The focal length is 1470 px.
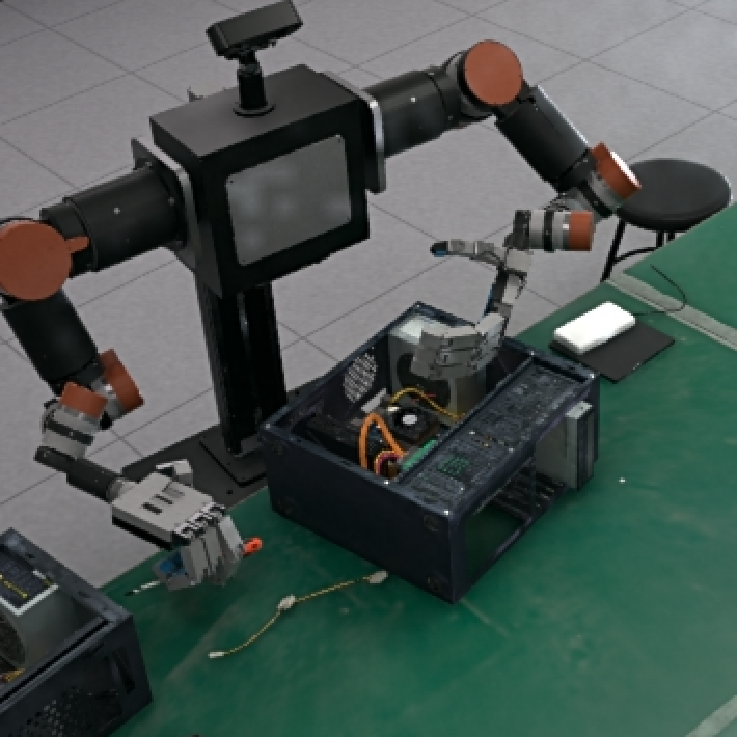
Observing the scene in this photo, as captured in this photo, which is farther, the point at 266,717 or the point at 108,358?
the point at 108,358

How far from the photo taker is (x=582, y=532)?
2328 mm

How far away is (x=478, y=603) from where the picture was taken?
2.23m

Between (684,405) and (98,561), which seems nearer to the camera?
(684,405)

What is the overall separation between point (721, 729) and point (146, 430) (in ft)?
7.01

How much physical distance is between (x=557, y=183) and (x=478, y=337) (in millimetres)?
553

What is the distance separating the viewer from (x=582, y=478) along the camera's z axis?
7.786ft

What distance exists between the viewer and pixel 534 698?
207.3 cm

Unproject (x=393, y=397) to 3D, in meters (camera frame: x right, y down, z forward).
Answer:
(0.044, 0.051, 2.561)

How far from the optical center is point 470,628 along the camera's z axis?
7.176ft

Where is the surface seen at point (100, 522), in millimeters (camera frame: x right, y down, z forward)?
(-643, 369, 3564)

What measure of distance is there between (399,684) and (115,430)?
1.88 m

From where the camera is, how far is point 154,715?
6.908 ft

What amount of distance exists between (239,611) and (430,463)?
368 millimetres

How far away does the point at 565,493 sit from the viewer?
94.61 inches

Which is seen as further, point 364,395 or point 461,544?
point 364,395

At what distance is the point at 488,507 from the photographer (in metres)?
2.39
